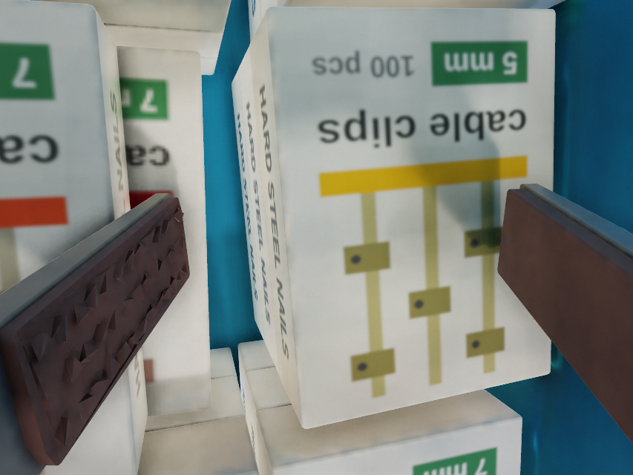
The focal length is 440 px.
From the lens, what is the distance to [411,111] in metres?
0.097

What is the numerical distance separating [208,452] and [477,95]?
10.5 centimetres

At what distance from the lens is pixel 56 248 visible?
81mm

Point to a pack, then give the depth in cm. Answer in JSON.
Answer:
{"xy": [386, 229], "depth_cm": 9.9}

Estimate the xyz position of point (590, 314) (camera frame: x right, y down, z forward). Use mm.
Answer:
(38, 11, 63)

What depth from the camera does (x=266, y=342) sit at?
0.476 ft

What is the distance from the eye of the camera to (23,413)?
49 mm

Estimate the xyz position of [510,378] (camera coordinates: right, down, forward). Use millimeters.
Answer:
(50, 36, 114)

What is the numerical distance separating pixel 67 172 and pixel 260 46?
0.047m

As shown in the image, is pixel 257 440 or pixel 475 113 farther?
pixel 257 440

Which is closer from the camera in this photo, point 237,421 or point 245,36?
point 237,421

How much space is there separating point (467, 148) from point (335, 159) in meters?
0.032

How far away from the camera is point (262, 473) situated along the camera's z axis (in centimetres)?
11.9

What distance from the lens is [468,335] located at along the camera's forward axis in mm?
109

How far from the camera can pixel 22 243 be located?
0.261 feet

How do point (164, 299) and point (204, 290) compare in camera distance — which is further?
point (204, 290)

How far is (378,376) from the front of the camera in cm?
10.3

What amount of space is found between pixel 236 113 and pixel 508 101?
0.088 m
